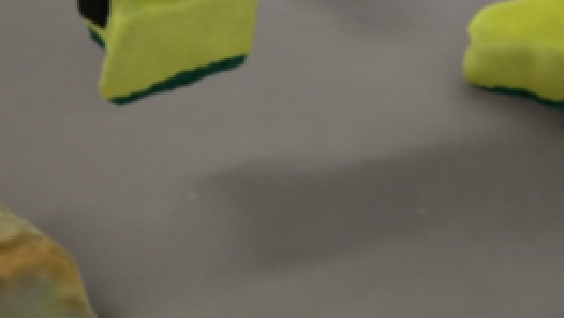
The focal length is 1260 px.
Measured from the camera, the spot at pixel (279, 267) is 389 millimeters away.
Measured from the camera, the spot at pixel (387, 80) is 529 millimeters away.
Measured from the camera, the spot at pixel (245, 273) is 384 millimeters away.
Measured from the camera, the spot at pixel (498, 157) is 469 millimeters away.
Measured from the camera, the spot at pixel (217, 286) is 377 millimeters away.
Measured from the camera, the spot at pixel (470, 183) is 449 millimeters away.
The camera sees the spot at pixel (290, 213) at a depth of 420 millimeters.
